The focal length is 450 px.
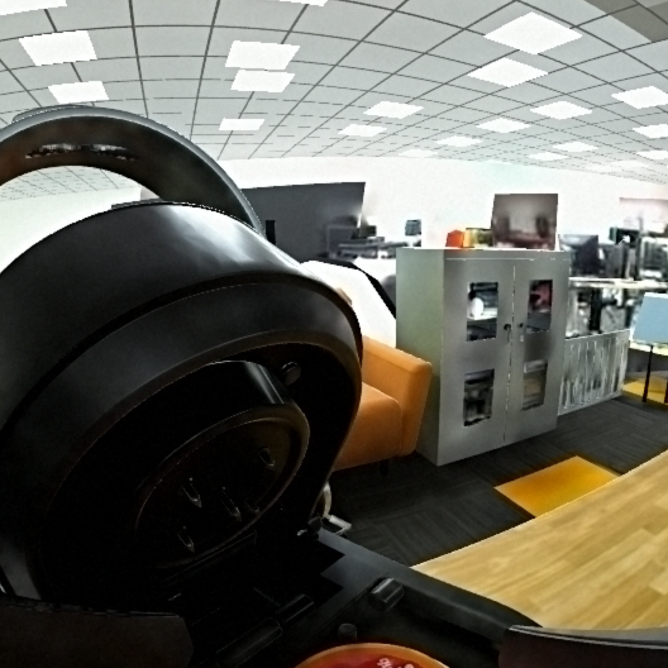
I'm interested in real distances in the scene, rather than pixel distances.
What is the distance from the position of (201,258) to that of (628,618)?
53.6 cm

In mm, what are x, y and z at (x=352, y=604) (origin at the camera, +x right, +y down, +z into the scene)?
(4, 85, 126)

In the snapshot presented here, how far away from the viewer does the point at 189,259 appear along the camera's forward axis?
2.86 inches

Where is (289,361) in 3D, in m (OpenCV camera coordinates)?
(-0.011, 0.007, 0.111)

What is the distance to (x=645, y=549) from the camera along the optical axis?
446mm

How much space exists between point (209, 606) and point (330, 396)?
0.249ft

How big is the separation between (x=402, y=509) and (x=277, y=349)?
75.36 inches

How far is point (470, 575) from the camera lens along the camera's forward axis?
1.545 ft

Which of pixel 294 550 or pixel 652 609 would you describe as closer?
pixel 294 550

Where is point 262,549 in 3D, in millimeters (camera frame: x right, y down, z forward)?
(-26, 74, 144)

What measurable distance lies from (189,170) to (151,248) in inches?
3.42

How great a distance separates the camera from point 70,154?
0.425 feet

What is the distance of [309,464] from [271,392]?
5.5 cm

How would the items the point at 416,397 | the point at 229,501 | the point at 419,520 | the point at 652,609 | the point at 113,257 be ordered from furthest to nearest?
1. the point at 416,397
2. the point at 419,520
3. the point at 652,609
4. the point at 229,501
5. the point at 113,257

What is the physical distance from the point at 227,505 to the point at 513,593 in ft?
1.566

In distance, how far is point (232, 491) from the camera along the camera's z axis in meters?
0.099

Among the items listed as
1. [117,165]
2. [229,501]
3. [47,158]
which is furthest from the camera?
[117,165]

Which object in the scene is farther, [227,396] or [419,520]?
[419,520]

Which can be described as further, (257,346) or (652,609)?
(652,609)

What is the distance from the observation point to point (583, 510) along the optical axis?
56.3 centimetres

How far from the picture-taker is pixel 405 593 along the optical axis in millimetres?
133

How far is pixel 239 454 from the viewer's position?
9.2 centimetres

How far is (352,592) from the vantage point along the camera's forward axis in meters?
0.131
